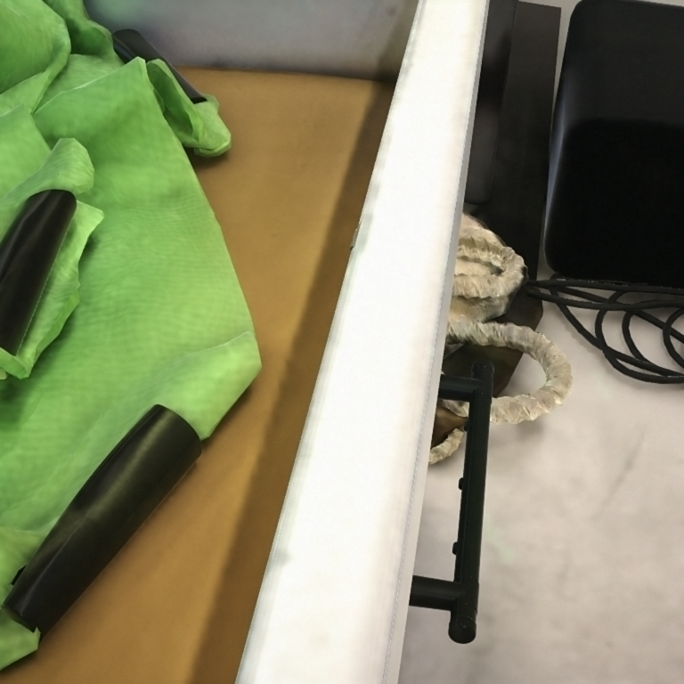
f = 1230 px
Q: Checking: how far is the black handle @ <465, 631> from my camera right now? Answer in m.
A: 0.600 m
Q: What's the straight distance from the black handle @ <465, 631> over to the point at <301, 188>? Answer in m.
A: 0.349 m
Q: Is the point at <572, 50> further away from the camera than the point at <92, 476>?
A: yes
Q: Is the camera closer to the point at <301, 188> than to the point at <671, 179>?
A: yes
